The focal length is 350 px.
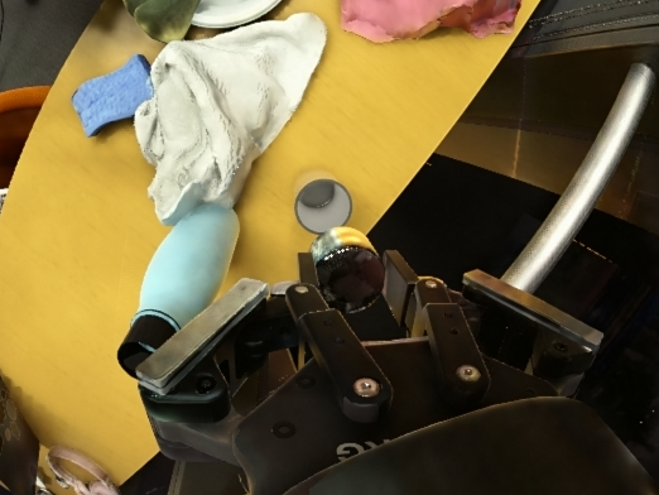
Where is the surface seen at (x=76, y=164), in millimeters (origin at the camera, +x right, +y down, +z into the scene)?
(-328, -99, 359)

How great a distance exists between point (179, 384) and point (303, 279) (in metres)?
0.07

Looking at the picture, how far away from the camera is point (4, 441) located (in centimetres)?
40.4

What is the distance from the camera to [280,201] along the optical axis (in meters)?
0.42

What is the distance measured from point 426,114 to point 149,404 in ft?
1.38

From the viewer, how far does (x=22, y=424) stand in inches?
19.79

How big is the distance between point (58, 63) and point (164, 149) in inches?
42.89

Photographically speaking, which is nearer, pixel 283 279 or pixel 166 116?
pixel 166 116

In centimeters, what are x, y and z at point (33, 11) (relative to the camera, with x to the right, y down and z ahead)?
(-111.2, -85.7, 74.3)

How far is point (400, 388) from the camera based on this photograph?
83 mm

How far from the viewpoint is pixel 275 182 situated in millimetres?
407

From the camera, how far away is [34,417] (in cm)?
52.6

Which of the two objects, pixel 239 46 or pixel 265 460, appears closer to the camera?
pixel 265 460

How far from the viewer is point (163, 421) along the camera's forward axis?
0.236ft

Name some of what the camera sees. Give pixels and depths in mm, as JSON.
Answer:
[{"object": "metallic cup", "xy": [330, 205], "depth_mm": 413}, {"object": "white cloth", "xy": [230, 114], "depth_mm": 319}]

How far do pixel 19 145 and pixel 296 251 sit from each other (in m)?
0.67

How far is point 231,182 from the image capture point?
342mm

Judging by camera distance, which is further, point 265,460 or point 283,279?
point 283,279
